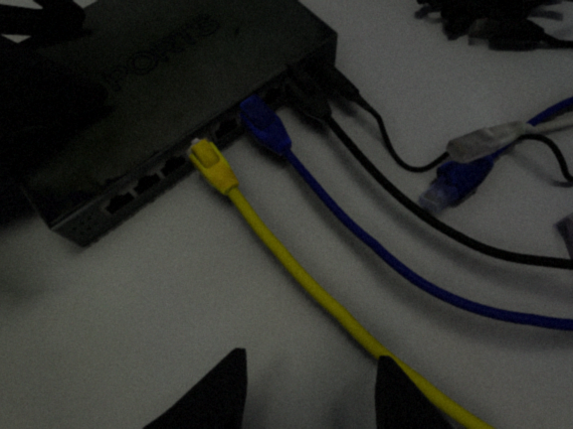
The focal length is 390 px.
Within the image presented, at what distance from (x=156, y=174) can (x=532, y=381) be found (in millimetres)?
184

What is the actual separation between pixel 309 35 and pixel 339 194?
0.263 feet

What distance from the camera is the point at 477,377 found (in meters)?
0.15

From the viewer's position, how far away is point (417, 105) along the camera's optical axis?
0.670 ft

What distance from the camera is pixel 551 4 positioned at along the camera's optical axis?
228 mm

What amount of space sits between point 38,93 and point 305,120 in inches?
4.90

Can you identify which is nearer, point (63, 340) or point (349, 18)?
point (63, 340)

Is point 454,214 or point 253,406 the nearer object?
point 253,406

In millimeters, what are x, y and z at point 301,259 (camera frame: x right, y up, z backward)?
(7, -20, -176)

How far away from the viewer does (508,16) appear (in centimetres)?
20.8

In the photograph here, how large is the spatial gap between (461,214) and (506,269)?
0.103 ft

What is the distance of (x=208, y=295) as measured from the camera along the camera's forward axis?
172 mm

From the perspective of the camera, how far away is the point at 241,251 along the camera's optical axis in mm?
179

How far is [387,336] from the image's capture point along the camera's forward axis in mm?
161

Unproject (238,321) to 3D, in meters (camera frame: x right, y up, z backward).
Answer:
(-0.020, -0.045, -0.167)

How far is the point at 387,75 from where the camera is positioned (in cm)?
21.3

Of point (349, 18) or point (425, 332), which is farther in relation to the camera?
point (349, 18)
